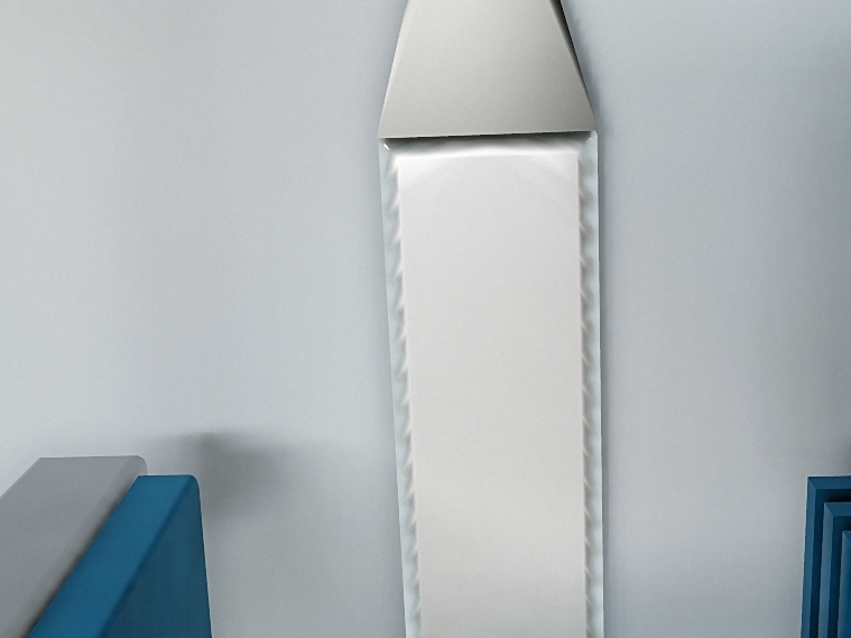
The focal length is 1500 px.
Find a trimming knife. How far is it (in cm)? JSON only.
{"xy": [477, 30], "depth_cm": 8.5}
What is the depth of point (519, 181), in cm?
8.7
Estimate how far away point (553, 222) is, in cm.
8.8
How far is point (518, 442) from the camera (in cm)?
9.2
